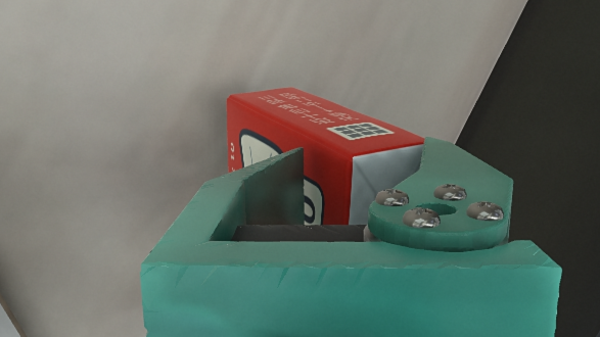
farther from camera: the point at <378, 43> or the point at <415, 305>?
The point at <378, 43> is farther.
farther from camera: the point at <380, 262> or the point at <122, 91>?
The point at <122, 91> is farther.
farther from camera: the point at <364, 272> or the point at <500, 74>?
The point at <500, 74> is farther.
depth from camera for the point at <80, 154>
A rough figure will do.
It's roughly 19 cm from the lens.
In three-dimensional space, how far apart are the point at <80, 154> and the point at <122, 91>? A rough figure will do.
Close to 3 cm.
